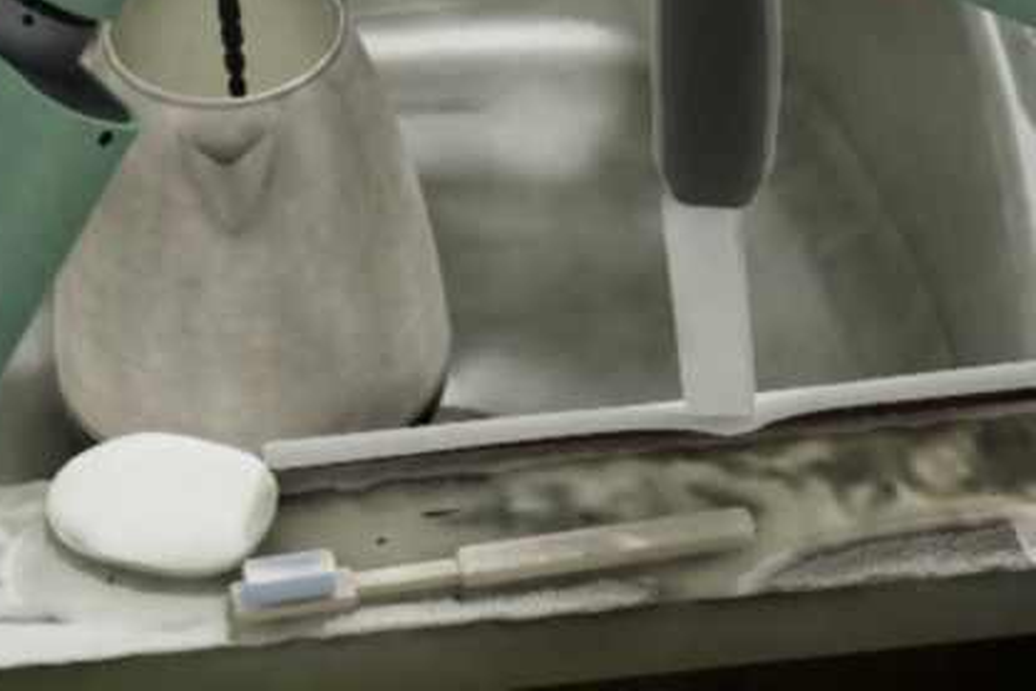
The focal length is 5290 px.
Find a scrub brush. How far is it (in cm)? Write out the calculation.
Location: (639, 543)
Opposite edges: (228, 593), (752, 519)
Size in the image = sqrt((752 - 228)**2 + (593 - 519)**2) = 529 px
Physical size ~ 14.4 cm
Distance = focal length * physical size / size in the image = 5290 * 14.4 / 529 = 144.0 cm
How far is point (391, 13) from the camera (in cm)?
217.6
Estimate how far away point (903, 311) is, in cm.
201.8
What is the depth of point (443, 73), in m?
2.156
